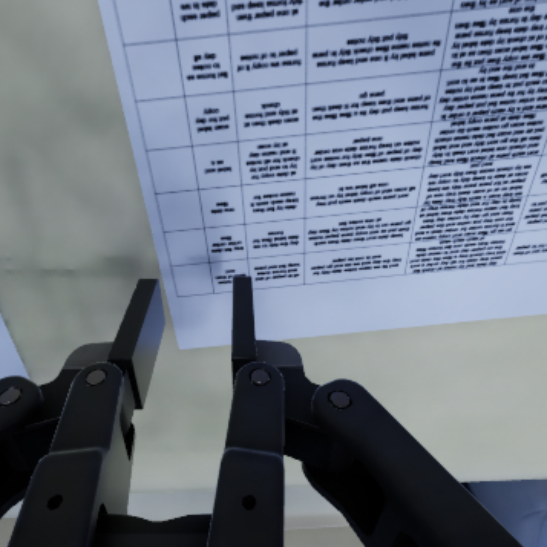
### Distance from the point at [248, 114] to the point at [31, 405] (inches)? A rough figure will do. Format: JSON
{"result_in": 4}

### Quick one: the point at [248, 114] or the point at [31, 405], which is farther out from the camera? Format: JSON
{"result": "point at [248, 114]"}

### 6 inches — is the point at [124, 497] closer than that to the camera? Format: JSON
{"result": true}

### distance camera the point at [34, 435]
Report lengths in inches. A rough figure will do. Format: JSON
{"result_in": 3}

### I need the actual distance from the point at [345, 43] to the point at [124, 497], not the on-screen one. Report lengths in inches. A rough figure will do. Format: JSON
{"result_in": 5}

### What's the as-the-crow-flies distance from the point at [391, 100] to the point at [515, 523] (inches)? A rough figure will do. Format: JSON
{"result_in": 61}

